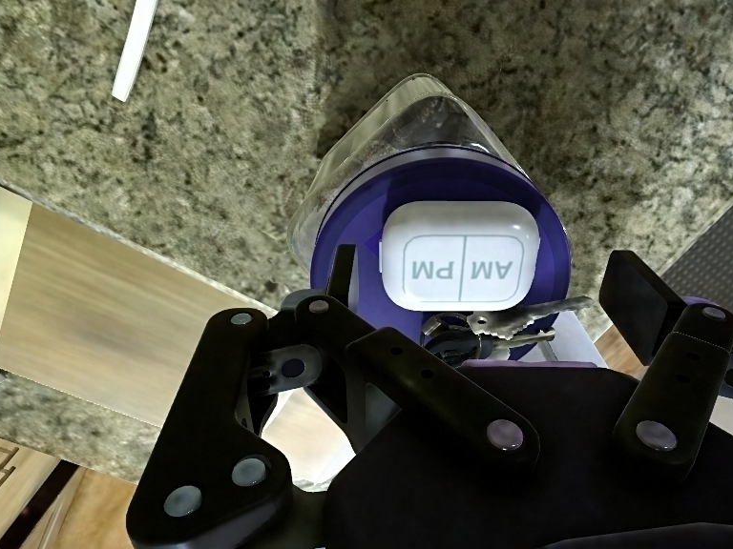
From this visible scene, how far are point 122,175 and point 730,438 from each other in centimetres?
39.1

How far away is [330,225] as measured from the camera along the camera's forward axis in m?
0.183

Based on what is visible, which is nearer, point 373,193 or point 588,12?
point 373,193

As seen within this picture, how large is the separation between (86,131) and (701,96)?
0.446 metres

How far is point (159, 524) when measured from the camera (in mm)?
66

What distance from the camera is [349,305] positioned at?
5.04 inches

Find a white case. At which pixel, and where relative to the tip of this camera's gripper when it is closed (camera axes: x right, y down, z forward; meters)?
(412, 263), offset (-0.024, 0.004, -0.004)

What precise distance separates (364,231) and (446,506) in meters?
0.128

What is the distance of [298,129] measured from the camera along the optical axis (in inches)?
13.18

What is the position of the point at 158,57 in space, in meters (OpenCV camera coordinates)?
(-0.141, -0.148, 0.317)

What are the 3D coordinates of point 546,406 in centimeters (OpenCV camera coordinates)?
(3.5, 2.6, 8.6)

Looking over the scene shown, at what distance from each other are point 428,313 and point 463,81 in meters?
0.195

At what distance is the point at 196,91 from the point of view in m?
0.326

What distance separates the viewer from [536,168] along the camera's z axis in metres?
0.340

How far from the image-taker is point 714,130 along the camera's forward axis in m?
0.320

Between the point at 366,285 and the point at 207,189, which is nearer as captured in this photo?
the point at 366,285

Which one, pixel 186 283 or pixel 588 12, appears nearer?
pixel 588 12

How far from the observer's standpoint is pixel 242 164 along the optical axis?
349 mm
